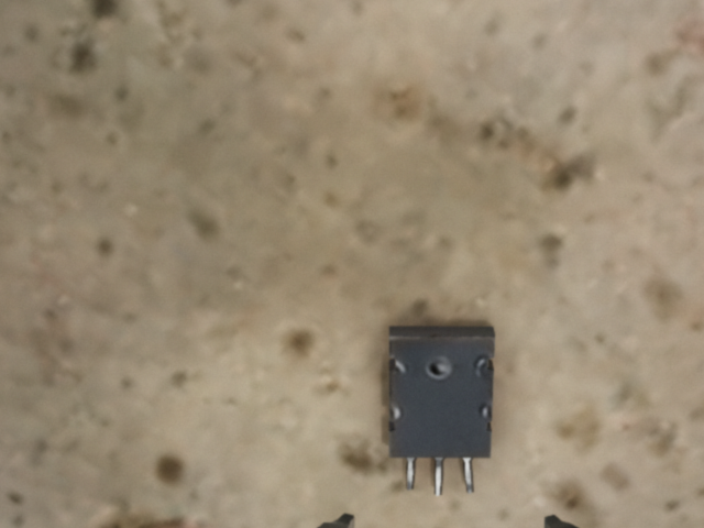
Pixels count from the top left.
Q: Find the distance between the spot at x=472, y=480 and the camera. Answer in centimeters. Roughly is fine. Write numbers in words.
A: Twenty-two centimetres.
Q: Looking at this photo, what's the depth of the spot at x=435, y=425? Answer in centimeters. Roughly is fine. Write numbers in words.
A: Twenty-one centimetres.
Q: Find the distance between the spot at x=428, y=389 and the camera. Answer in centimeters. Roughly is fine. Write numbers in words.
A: Twenty-one centimetres.
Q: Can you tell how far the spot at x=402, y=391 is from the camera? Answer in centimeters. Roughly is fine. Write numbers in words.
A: Twenty-one centimetres.
